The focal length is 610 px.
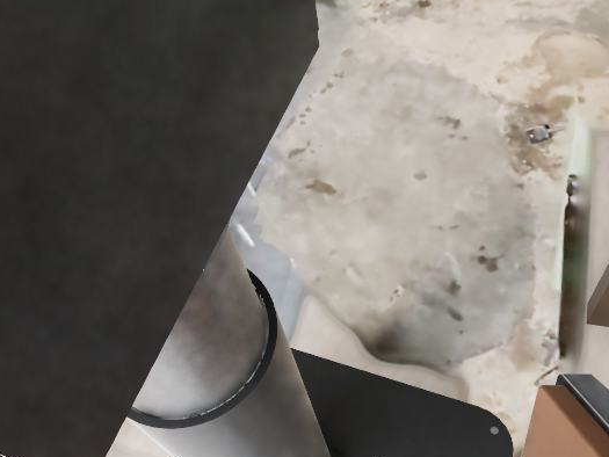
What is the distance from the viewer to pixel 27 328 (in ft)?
0.638

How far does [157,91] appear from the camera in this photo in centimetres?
24.0

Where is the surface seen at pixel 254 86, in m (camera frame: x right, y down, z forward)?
(-0.026, -0.070, 0.319)

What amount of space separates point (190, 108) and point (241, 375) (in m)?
0.245

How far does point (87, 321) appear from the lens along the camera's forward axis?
0.225 metres

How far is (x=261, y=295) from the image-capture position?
0.503 meters

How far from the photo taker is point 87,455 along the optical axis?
0.792 feet

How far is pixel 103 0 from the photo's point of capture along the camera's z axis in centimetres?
20.3

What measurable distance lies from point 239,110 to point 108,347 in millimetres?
134

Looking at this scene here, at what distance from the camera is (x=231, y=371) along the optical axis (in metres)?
0.434

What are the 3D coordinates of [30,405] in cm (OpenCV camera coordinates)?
(-9.7, 6.2, 20.3)

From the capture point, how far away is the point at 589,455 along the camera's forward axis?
0.071 metres

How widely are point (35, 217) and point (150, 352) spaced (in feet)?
0.343

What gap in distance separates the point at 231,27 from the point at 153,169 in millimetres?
80

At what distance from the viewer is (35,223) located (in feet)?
0.624

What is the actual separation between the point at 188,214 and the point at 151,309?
0.155 feet

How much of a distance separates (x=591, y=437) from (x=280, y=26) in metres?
0.293

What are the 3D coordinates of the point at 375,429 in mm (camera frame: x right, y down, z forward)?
(117, 339, 1013)
